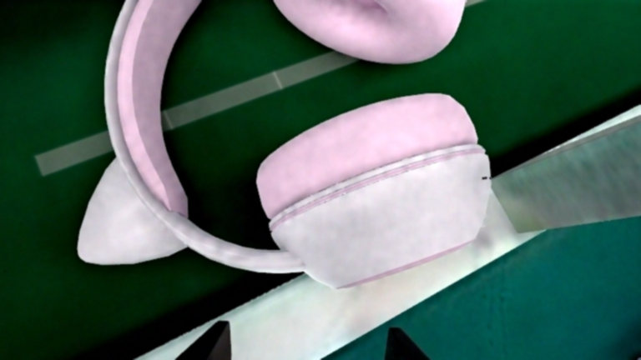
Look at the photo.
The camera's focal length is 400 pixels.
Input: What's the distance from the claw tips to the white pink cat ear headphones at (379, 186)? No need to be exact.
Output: 6 cm.
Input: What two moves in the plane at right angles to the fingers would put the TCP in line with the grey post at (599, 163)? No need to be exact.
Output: Right: 12 cm and up: 2 cm.
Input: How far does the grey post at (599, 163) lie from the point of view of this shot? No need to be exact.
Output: 16 cm.
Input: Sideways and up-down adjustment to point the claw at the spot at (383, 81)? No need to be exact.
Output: Right: 4 cm and up: 4 cm.
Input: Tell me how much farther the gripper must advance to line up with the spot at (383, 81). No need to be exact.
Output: 17 cm.
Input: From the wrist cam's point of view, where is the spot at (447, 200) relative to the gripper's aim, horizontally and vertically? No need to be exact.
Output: Right: 5 cm and up: 2 cm.
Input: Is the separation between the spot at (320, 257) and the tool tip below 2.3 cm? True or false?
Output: False.
